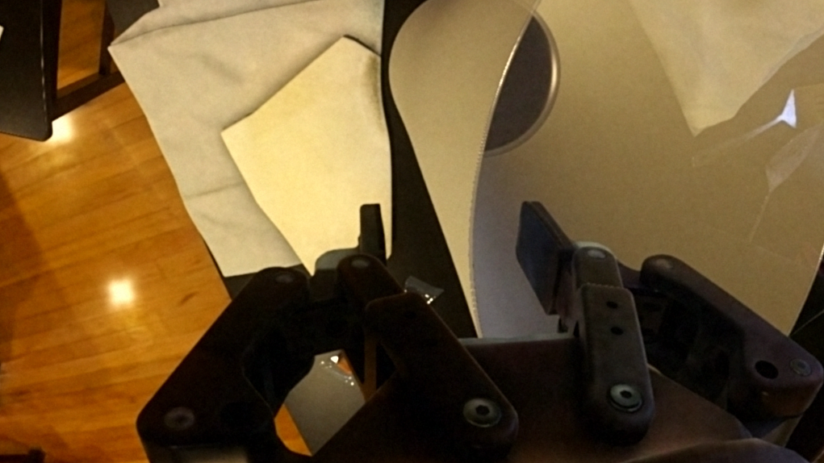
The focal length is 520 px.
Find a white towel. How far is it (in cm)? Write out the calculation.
Pixel: (247, 60)
Edges: (169, 166), (380, 63)
Size in pixels = √((380 - 169)² + (166 - 63)²) = 235 px
True size ≈ 20.4 cm
Distance = focal length · true size / size in pixels = 520 · 20.4 / 235 = 45.1 cm
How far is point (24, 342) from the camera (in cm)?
150.0
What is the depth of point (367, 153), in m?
0.448
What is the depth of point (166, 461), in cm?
7.7
